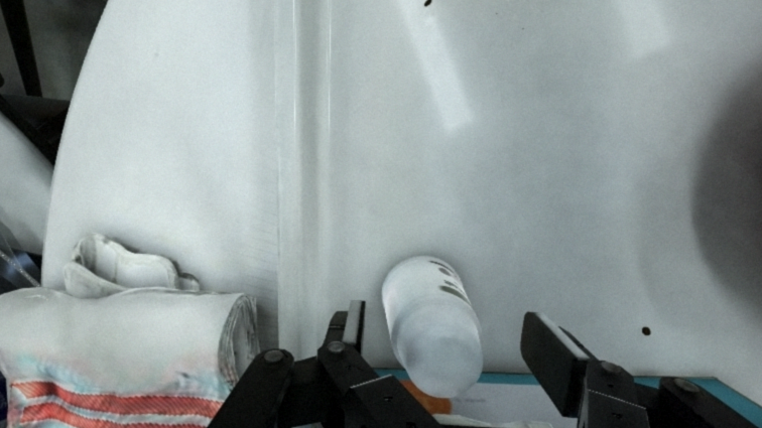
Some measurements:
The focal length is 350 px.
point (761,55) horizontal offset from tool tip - Right by 17 centimeters
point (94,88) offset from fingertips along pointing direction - 5 centimeters
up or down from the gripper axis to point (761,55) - Up
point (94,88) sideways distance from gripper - Left by 19 centimeters
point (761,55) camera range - 18 centimeters
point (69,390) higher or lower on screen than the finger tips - Lower
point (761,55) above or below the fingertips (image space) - Above
